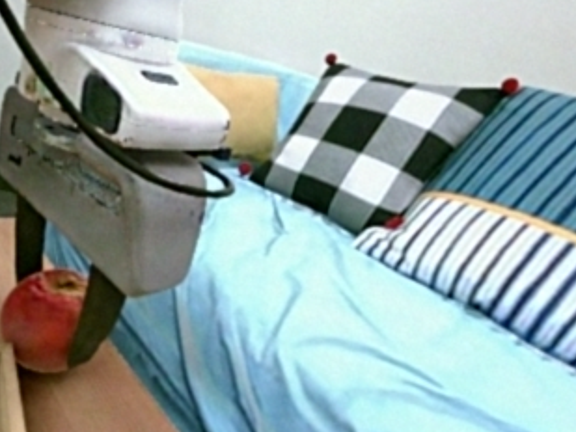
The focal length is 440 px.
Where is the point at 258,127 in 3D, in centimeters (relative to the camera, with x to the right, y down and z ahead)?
(-10.6, -20.4, 109.3)

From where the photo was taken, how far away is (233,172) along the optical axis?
3.545ft

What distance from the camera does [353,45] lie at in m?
1.717

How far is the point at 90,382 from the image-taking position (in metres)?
0.302

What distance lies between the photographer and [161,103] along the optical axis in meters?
0.194

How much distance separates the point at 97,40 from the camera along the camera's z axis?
0.661 feet

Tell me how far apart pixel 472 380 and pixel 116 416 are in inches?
16.58

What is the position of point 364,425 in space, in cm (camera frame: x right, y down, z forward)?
(5.9, 21.1, 46.6)

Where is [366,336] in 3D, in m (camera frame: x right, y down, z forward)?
(0.072, 0.148, 0.568)

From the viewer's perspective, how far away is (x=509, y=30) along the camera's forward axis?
1799 mm

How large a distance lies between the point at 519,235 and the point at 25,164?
0.683 m

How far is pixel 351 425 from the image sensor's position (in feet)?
1.538

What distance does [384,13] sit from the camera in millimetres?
1704

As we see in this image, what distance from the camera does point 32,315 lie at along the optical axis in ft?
0.848
